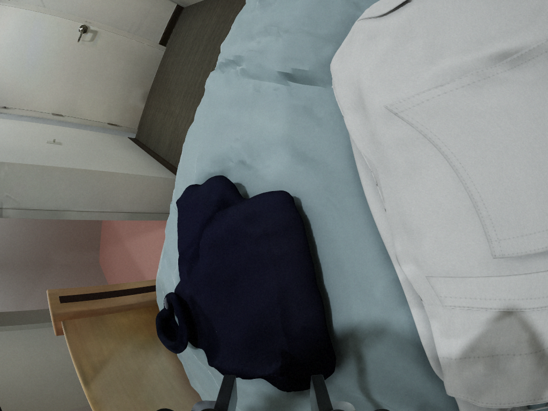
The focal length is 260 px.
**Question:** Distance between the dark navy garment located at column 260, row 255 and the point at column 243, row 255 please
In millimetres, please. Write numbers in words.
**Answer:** twenty millimetres

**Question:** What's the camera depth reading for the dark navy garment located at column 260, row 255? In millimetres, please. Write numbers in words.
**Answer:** two hundred fifteen millimetres

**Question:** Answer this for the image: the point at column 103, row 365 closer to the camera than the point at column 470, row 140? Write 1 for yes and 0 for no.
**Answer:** 0

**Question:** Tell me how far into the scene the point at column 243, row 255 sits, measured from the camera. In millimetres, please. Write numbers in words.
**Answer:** two hundred twenty-six millimetres

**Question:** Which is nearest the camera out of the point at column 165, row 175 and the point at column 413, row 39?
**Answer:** the point at column 413, row 39

